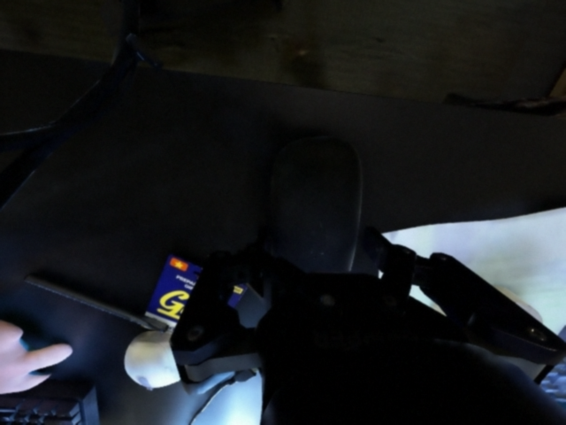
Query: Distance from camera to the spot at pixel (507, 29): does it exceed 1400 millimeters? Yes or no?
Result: no
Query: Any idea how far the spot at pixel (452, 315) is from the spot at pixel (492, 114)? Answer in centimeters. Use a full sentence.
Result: The real-world distance between the spot at pixel (452, 315) and the spot at pixel (492, 114) is approximately 17.3 centimeters.
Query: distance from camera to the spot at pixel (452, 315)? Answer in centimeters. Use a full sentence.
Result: The spot at pixel (452, 315) lies at roughly 9.5 centimeters from the camera.
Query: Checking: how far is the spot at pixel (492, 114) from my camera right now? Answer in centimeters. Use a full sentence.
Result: The spot at pixel (492, 114) sits 15.0 centimeters from the camera.
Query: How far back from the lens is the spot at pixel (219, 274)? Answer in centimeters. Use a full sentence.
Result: The depth of the spot at pixel (219, 274) is 9.0 centimeters.
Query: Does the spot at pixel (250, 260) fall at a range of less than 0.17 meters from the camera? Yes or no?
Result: yes
